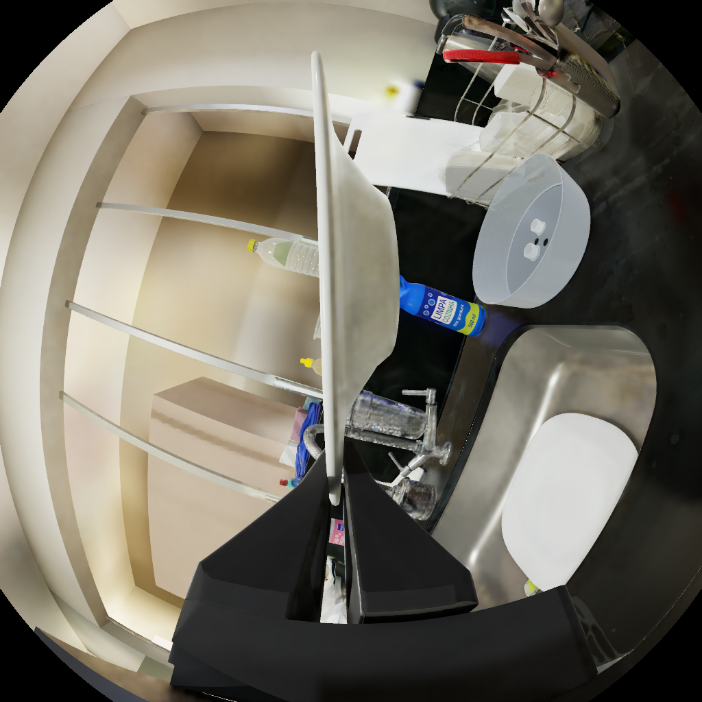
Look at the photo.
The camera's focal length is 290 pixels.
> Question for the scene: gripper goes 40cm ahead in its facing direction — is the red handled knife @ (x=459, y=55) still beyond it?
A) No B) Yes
A
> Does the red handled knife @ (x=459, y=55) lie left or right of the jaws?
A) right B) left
A
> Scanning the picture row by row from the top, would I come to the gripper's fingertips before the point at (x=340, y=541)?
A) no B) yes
B
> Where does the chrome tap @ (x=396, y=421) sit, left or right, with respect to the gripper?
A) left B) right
B
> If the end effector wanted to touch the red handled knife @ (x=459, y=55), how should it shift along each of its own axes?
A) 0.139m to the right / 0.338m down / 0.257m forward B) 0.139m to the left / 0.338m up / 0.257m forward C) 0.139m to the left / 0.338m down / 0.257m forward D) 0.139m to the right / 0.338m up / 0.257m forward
D
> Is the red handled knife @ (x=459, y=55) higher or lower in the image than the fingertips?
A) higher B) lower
A
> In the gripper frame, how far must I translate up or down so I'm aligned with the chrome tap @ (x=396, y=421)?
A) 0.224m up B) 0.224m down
B
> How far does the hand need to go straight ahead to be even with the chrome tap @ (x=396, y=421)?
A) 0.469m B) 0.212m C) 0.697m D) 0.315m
D
